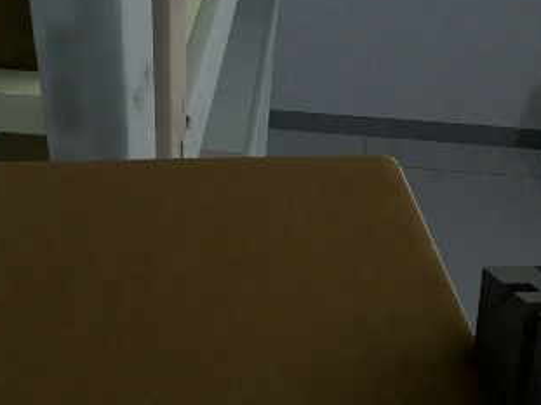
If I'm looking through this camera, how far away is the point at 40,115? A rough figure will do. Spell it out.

Forty-four centimetres.

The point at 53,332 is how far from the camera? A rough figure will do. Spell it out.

Seven centimetres.

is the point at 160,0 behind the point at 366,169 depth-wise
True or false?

True.

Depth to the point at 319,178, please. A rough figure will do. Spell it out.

Nine centimetres.

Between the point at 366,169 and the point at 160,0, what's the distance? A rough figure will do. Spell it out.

Twenty-six centimetres.

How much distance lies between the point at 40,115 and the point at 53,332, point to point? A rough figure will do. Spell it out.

Thirty-nine centimetres.

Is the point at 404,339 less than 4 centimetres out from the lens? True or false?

False.

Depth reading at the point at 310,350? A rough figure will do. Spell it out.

Seven centimetres.

